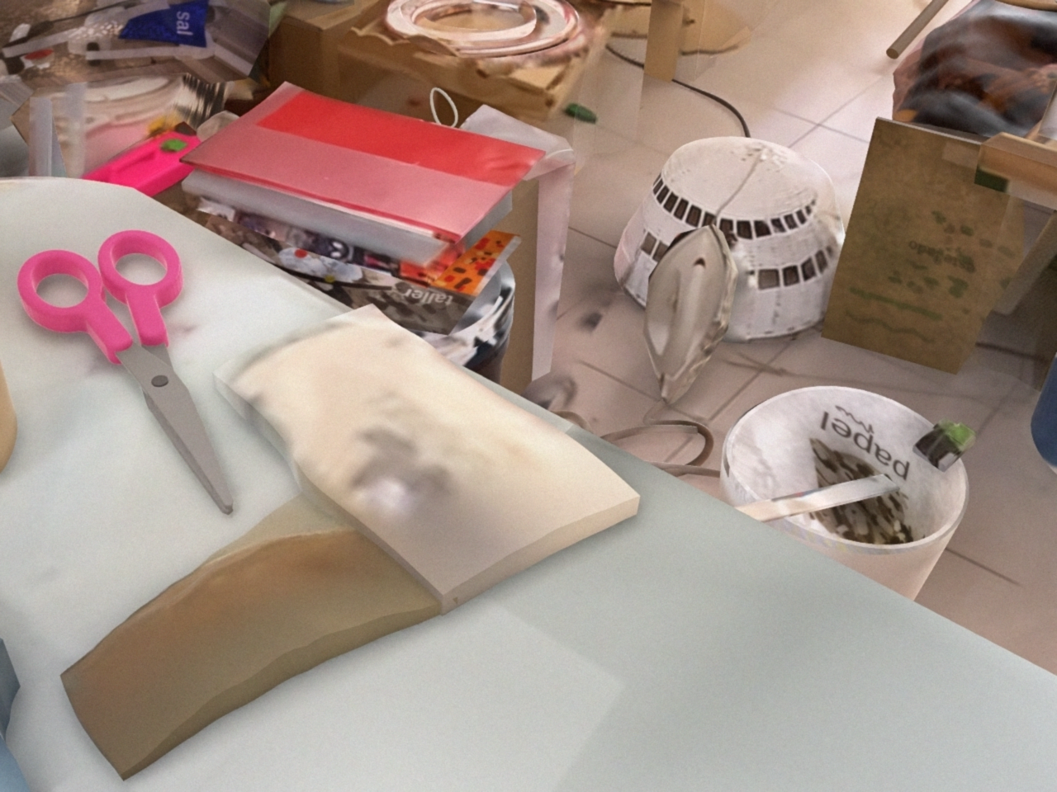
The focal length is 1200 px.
[request] What is the true length of the beige clothes iron near (680, 338), not its size in pixels?
a: 41.5 centimeters
b: 25.4 centimeters
[reply] b
[request] I want the one farther from the camera, the pink handled scissors near (178, 415) or the brown curved strip near (154, 692).
a: the pink handled scissors
b: the brown curved strip
[reply] a
[request] The beige clothes iron near (680, 338) is how far from the camera?
a: 83.4 centimeters
b: 238.4 centimeters
c: 168.0 centimeters
d: 118.4 centimeters
[reply] c
[request] how long is the brown curved strip near (154, 692)
a: 5.8 centimeters
b: 15.2 centimeters
c: 9.4 centimeters
d: 3.6 centimeters
[reply] c
[request] To pick up the beige clothes iron near (680, 338), how wide is it across?
a: 11.9 centimeters
b: 5.6 centimeters
[reply] a
